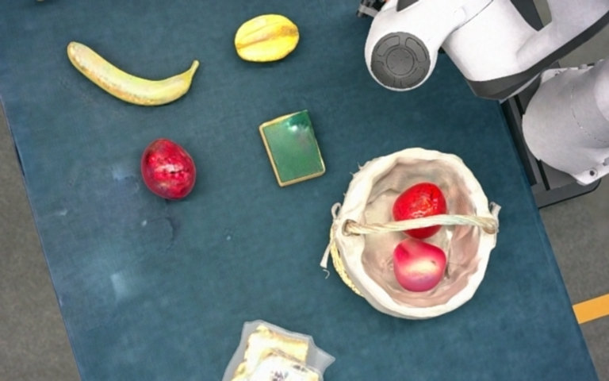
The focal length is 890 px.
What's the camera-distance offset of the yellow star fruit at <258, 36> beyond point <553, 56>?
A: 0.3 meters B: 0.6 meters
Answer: A
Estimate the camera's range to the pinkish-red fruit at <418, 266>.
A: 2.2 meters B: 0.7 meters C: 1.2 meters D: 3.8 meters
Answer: C
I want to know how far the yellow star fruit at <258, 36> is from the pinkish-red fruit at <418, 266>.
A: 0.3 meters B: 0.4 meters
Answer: B
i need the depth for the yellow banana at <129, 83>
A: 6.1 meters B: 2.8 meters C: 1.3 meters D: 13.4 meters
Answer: C
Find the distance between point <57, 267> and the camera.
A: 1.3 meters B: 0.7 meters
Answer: A
